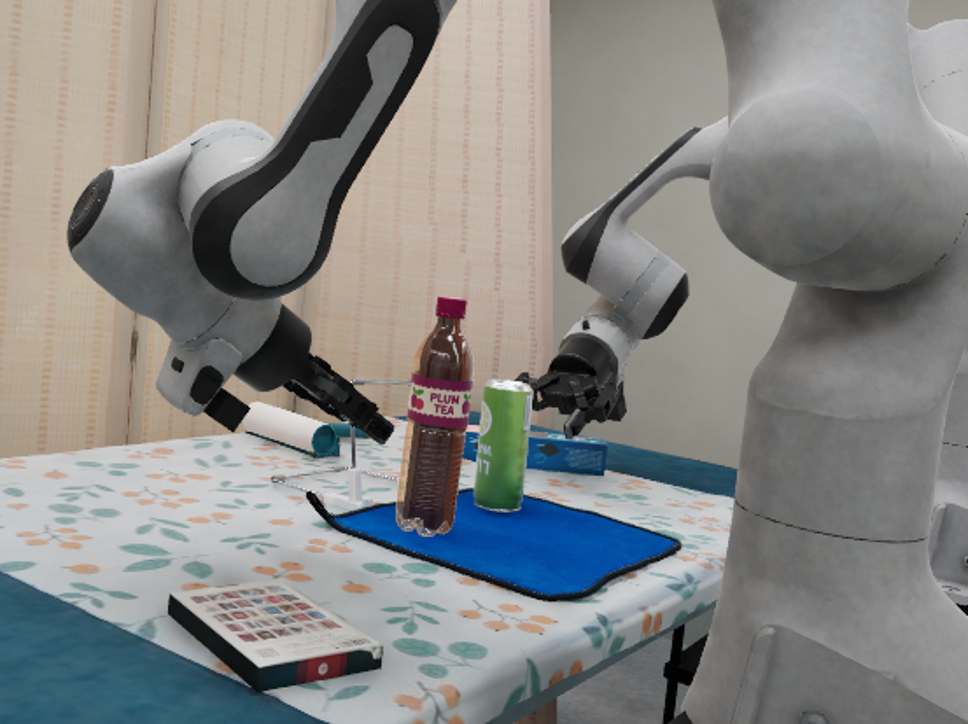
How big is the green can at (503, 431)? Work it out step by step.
Physical size ≈ 15.3 cm
Edges: (496, 512), (509, 379)
Size in pixels = √((509 − 496)² + (512 − 379)²) = 134 px
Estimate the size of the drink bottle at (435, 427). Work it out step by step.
Physical size ≈ 22.1 cm
Edges: (423, 536), (449, 318)
Size in pixels = √((449 − 423)² + (536 − 318)²) = 220 px
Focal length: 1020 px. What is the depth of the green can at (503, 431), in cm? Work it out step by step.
Depth = focal length × physical size / size in pixels = 1020 × 15.3 / 134 = 116.5 cm
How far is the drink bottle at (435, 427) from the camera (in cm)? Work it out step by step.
Depth = focal length × physical size / size in pixels = 1020 × 22.1 / 220 = 102.5 cm
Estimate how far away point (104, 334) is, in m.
1.474
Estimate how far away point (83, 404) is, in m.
1.469
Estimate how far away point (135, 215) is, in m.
0.771
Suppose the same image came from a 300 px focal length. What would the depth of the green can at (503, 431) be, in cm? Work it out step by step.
Depth = focal length × physical size / size in pixels = 300 × 15.3 / 134 = 34.3 cm
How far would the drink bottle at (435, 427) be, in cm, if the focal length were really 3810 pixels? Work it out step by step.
Depth = focal length × physical size / size in pixels = 3810 × 22.1 / 220 = 382.7 cm
